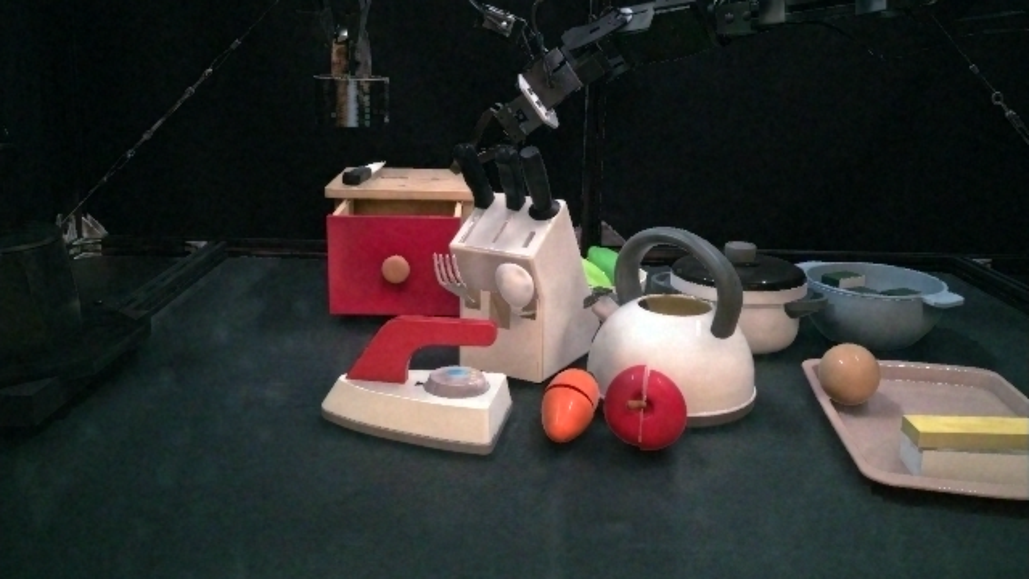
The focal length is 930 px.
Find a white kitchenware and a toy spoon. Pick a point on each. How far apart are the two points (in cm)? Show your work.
White kitchenware: pixel (642, 327), depth ~ 63.7 cm
Toy spoon: pixel (510, 282), depth ~ 64.7 cm
Offset in the image plane ~ 9.5 cm
Depth offset = 64.7 - 63.7 = 1.0 cm
Total distance = sqrt(offset in the image plane**2 + depth offset**2) = sqrt(9.5**2 + 1.0**2) = 9.6 cm
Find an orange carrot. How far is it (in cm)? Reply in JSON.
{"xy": [566, 393], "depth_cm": 59.6}
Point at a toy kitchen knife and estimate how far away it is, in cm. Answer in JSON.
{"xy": [504, 161], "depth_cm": 64.5}
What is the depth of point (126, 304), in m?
0.82
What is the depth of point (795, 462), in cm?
58.0
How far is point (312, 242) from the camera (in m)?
1.07
